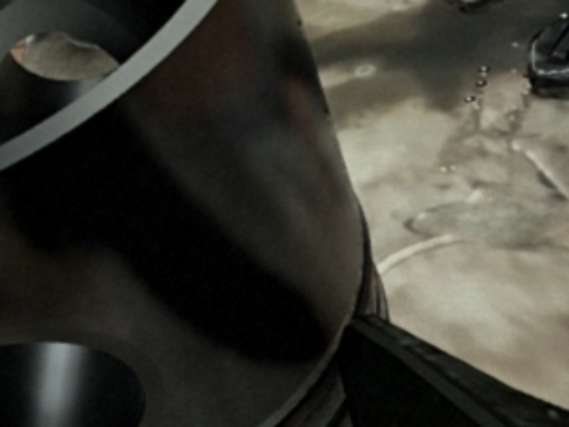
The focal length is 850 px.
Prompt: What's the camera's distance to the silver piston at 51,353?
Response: About 15.4 cm

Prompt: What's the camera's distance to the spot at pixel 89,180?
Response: About 10.2 cm

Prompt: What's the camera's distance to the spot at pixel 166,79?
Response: About 10.3 cm

